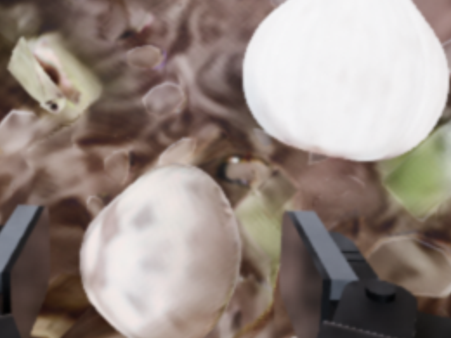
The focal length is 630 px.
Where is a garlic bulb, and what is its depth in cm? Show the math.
Position in the image: (158, 243)
Edges: (107, 319), (226, 200)
Size in the image = √((226 - 107)² + (319 - 200)²) = 168 px
Actual size ≈ 3.9 cm
Depth = focal length · actual size / size in the image = 630 · 3.9 / 168 = 14.6 cm
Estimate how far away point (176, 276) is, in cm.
13.8
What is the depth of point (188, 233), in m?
0.142
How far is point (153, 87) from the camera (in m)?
0.191
